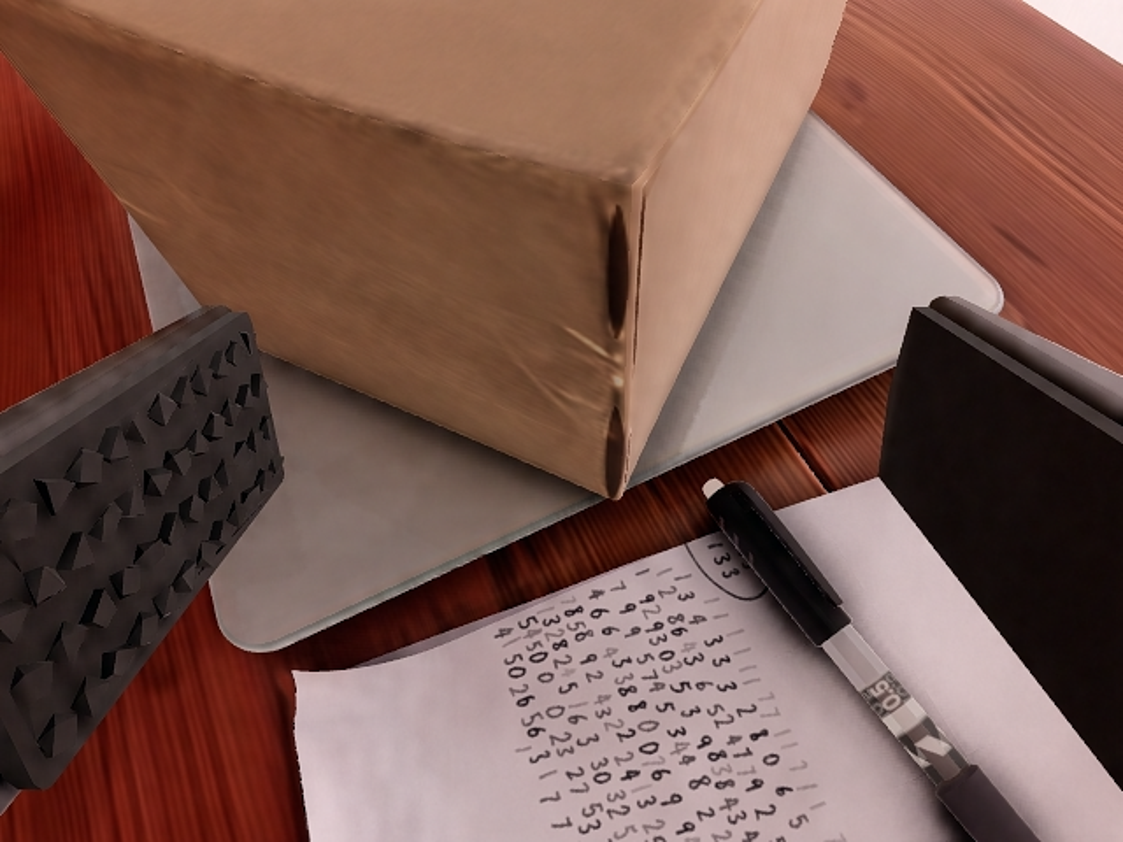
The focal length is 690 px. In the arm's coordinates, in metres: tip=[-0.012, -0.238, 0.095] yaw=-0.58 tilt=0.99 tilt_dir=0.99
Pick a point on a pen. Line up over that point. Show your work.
Pen: at (764, 537)
Where the gripper would land: (583, 625)
Offset right in the picture ≈ 0.050 m
Offset up in the picture ≈ 0.021 m
Picture right, in the arm's axes = (cos(yaw), sin(yaw)) = (cos(-0.58), sin(-0.58)) = (0.836, -0.548)
Picture up, in the arm's axes = (-sin(yaw), cos(yaw)) = (0.548, 0.836)
Move = offset right * picture right + offset up * picture up = 0.050 * (0.836, -0.548) + 0.021 * (0.548, 0.836) = (0.053, -0.010) m
Target = tip + move = (-0.012, -0.238) + (0.053, -0.010) = (0.041, -0.248) m
Distance to move = sqrt(0.053^2 + (-0.010)^2) = 0.054 m
Already lined up (within 0.02 m)? 0.054 >= 0.02, so no
